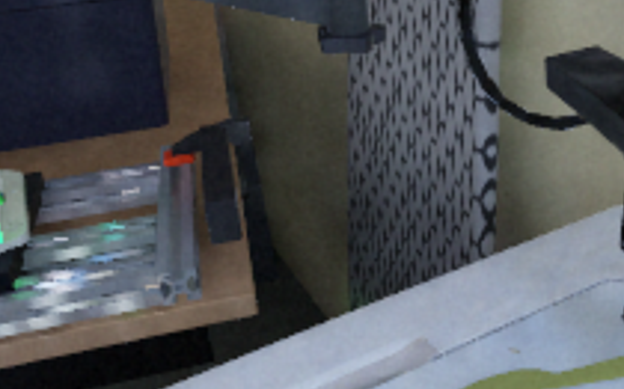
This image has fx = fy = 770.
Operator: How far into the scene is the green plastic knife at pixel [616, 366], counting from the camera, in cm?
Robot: 50
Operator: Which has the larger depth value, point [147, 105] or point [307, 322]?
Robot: point [307, 322]
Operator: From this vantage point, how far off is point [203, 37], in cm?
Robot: 144
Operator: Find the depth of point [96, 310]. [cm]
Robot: 77
